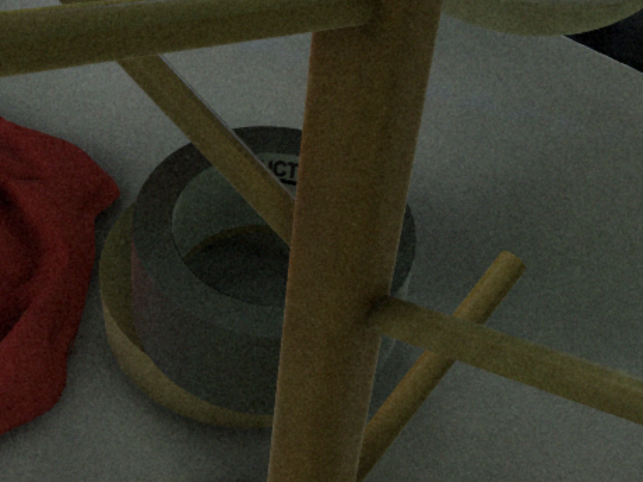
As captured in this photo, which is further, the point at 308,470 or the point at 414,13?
the point at 308,470

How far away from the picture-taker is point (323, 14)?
0.235 meters

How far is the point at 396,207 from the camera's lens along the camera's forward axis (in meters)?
0.290

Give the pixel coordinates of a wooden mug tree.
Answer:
[343,187]

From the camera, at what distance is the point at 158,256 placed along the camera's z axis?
1.673ft

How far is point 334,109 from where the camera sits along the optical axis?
267mm

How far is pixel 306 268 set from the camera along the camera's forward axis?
0.303m

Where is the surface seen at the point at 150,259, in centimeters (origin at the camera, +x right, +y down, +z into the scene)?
(-6.0, 0.6, 50.9)

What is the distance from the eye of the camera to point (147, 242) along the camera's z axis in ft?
1.686

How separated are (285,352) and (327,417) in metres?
0.019

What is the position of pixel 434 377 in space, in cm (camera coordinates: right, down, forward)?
(3.1, 3.7, 39.5)

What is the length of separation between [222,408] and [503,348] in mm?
273

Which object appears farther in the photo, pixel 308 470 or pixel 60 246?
pixel 60 246

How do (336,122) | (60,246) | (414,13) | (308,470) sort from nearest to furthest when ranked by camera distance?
(414,13) → (336,122) → (308,470) → (60,246)

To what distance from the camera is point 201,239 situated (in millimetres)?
571

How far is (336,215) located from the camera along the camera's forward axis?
0.285m

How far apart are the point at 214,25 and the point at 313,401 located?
0.136 metres

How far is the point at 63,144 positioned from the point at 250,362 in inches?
6.87
